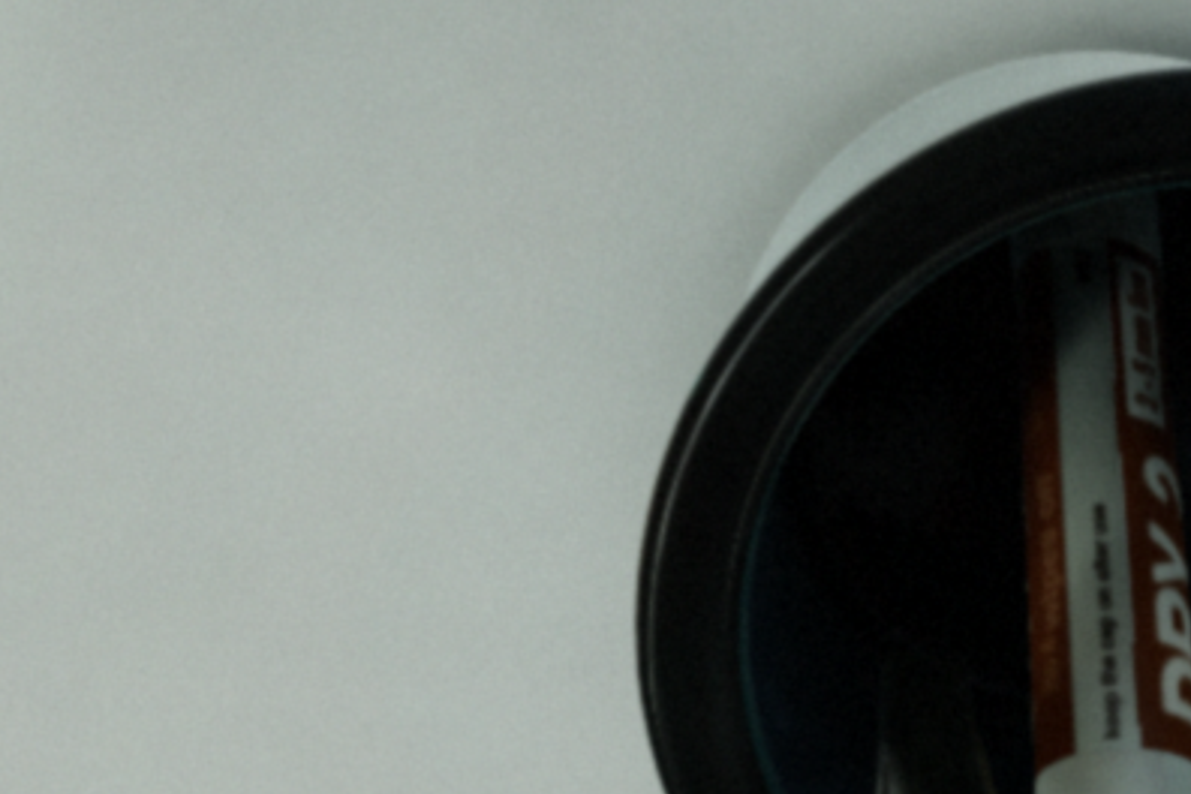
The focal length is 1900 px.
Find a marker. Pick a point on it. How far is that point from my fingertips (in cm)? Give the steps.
Where the fingertips would meet: at (1139, 754), depth ≈ 17.3 cm
Marker: at (1084, 672), depth ≈ 18.9 cm
Ahead = object depth - fingertip depth = 18.9 - 17.3 = 1.6 cm
Right of the fingertips ≈ -0.3 cm
Down from the fingertips ≈ -0.6 cm
Distance = √(ahead² + right² + down²) = √(1.6² + (-0.3)² + (-0.6)²) = 1.7 cm
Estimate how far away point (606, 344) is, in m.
0.26
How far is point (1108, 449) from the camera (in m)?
0.20
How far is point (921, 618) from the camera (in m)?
0.26
